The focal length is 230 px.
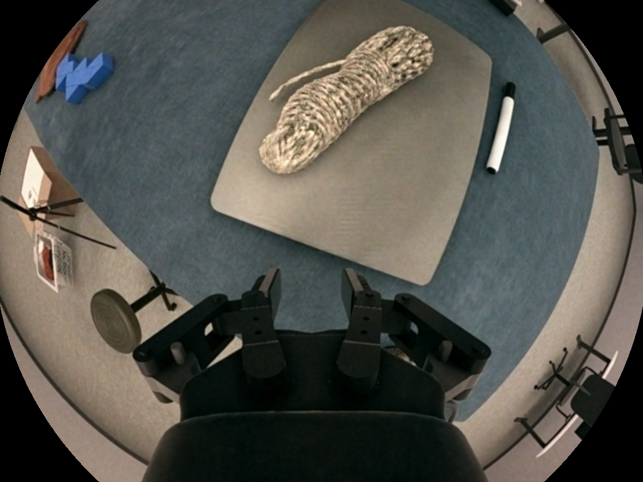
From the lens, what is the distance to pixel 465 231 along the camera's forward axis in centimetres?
20.9

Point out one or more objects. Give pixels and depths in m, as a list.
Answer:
- tripod (77, 200): 0.529 m
- basket (67, 260): 0.770 m
- white marker (500, 136): 0.180 m
- stool (122, 338): 0.494 m

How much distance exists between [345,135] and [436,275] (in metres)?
0.165

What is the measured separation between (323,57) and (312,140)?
95 mm

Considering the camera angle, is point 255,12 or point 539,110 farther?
point 539,110

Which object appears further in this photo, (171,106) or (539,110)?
(539,110)

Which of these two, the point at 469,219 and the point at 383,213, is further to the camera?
the point at 469,219

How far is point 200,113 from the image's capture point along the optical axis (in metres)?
0.171

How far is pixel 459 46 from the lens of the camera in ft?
0.509

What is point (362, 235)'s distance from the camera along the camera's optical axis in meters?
0.186

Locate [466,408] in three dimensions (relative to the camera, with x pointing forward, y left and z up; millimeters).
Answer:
(275, -269, -311)

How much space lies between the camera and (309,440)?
2.0cm

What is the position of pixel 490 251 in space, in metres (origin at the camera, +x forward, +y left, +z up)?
(0.216, -0.201, -0.013)

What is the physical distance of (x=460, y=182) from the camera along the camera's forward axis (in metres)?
0.184

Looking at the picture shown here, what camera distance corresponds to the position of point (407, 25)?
0.150 meters

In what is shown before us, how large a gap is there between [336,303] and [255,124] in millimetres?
178

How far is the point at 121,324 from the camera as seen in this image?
48.3 cm

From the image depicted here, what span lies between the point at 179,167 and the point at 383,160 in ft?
0.614
